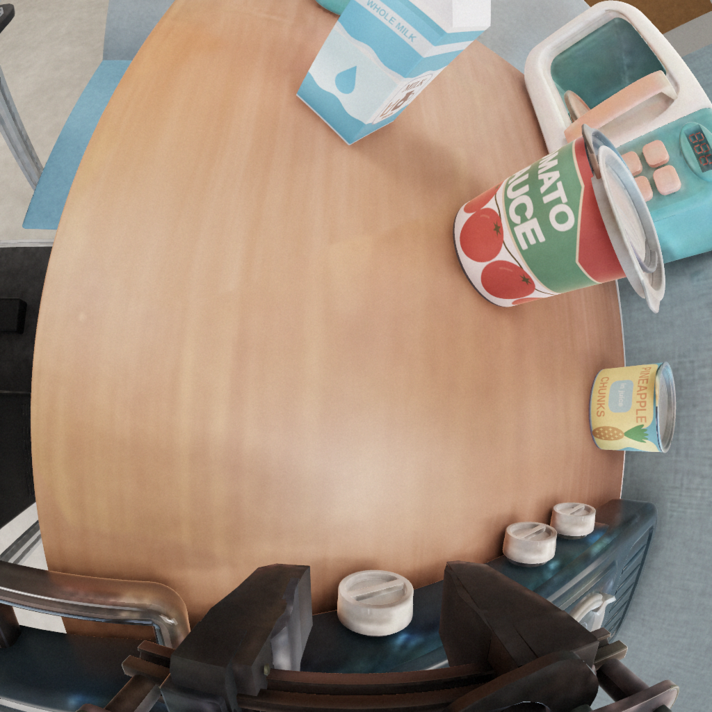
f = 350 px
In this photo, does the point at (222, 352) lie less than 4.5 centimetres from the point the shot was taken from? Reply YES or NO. NO
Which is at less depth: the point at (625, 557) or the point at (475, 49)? the point at (625, 557)
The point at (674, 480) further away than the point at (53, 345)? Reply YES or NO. YES
